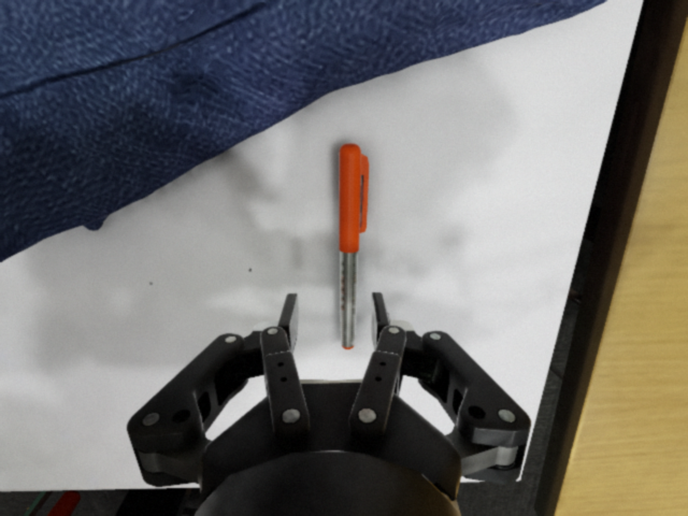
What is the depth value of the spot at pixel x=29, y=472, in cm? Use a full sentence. The camera sees the spot at pixel x=29, y=472 at a depth of 31.9 cm.
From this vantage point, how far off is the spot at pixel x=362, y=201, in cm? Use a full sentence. The spot at pixel x=362, y=201 sits 21.0 cm from the camera.
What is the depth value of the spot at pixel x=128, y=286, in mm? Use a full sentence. The spot at pixel x=128, y=286 has a depth from the camera of 242 mm.
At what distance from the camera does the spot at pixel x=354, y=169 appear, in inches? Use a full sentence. The z-distance from the camera to the spot at pixel x=354, y=169 is 7.7 in.
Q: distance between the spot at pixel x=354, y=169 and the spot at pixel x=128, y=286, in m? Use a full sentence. Taking depth into account, the spot at pixel x=354, y=169 and the spot at pixel x=128, y=286 are 0.173 m apart.
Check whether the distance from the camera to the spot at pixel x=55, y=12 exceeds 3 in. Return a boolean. true
